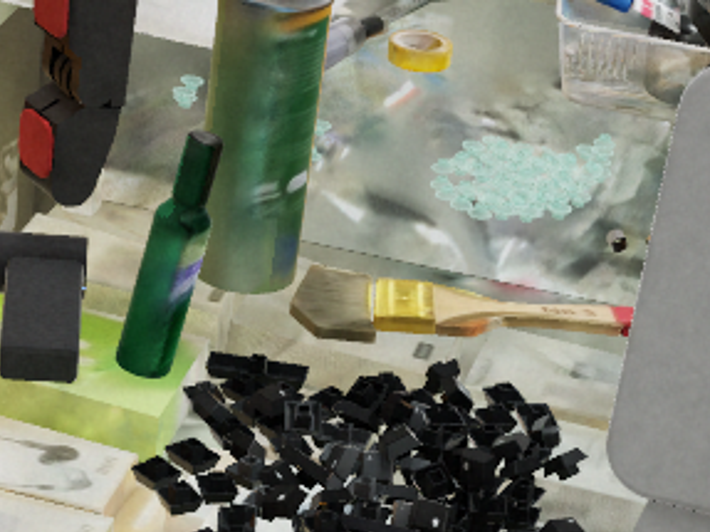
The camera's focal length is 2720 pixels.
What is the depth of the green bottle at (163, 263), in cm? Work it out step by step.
True size ≈ 2.9 cm
Opposite edges: (141, 257), (197, 273)
Apparent size = sqrt((197 - 141)^2 + (273 - 257)^2) = 58 px
Distance from the camera = focal length * true size / apparent size = 2720 * 2.9 / 58 = 136.0 cm
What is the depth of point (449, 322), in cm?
144.7
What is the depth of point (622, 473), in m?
0.69
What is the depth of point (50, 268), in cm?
140.0
